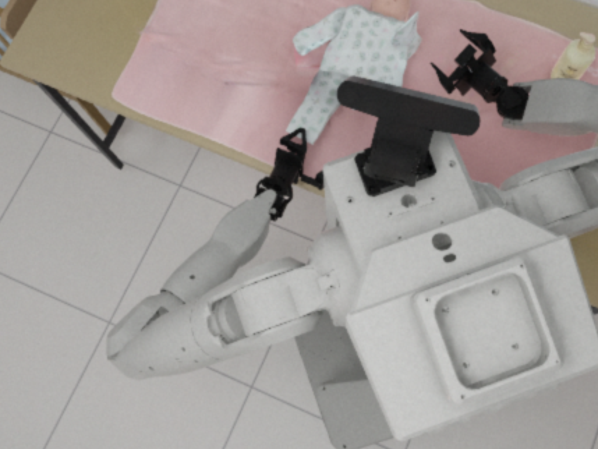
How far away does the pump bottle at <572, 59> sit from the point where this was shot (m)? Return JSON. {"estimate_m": 1.46}
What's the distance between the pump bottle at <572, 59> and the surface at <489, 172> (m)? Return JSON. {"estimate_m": 0.33}
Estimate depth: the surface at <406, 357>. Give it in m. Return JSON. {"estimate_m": 0.65}
